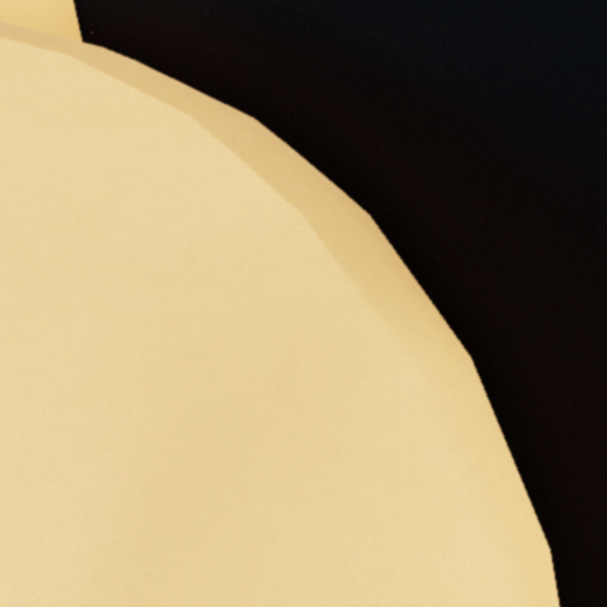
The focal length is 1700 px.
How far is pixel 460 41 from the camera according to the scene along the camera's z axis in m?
0.119

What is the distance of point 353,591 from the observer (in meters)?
0.104

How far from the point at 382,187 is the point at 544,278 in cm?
1.5

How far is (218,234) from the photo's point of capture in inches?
4.43

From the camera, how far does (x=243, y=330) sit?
0.362 ft

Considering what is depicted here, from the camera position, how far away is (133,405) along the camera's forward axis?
0.113 meters

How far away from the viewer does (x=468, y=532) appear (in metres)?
0.101

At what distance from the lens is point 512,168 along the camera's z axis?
4.70 inches

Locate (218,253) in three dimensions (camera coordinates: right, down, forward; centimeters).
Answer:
(-0.6, -0.3, 11.2)

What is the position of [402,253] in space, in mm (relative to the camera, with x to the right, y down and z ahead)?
(7, -4, 128)

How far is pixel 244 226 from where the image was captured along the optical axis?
4.40 inches

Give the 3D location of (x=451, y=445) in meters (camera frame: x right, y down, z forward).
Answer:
(0.009, 0.009, 0.102)

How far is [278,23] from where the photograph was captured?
130 mm
